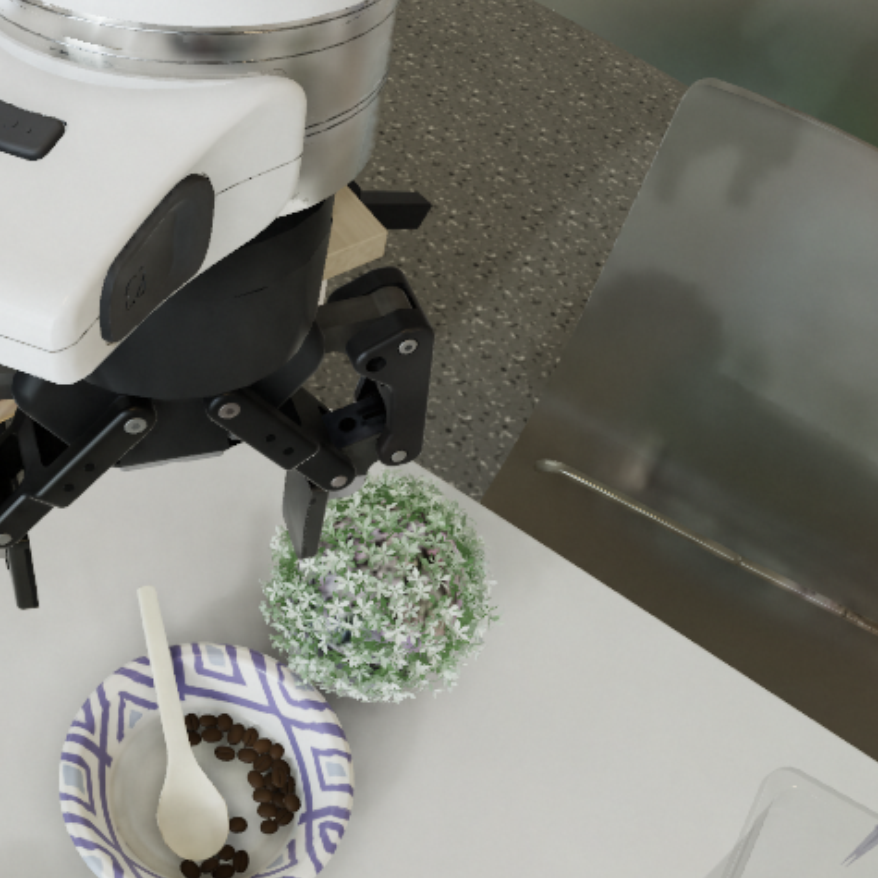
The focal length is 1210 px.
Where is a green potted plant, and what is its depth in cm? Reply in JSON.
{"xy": [405, 560], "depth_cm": 59.2}
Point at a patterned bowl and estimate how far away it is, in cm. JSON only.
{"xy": [111, 806], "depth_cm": 61.3}
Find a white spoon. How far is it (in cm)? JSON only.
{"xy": [195, 801], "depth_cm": 61.7}
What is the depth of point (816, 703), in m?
1.043
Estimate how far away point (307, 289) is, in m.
0.274
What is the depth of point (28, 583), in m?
0.354
